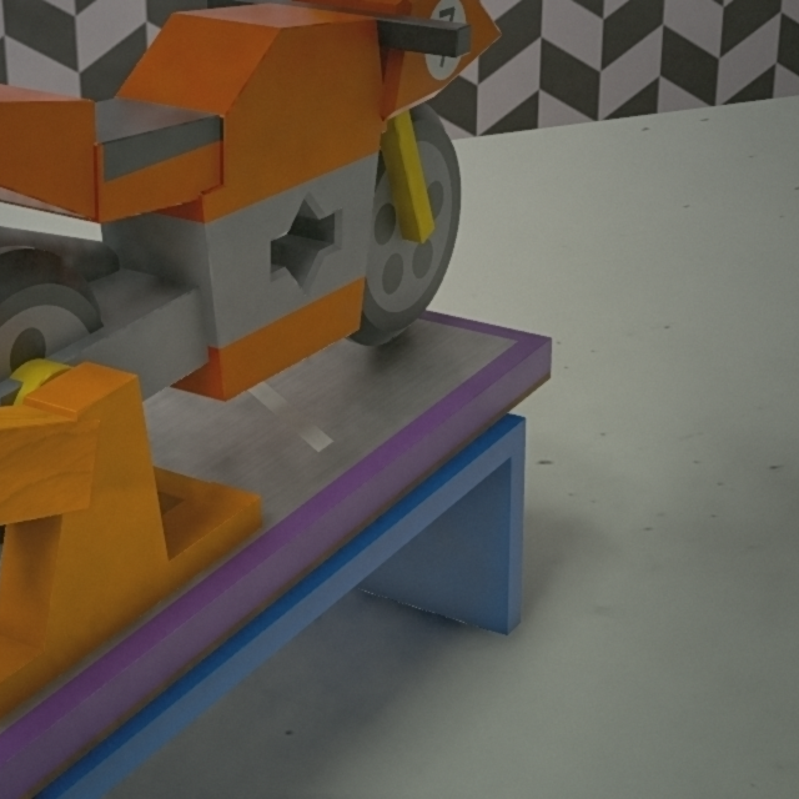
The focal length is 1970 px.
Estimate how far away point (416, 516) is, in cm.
34.5
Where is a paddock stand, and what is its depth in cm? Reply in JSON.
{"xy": [60, 592], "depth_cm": 27.9}
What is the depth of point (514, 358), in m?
0.378
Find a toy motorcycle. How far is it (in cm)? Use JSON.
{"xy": [264, 259], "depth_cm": 32.3}
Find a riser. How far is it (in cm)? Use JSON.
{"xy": [396, 558], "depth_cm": 39.9}
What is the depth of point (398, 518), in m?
0.341
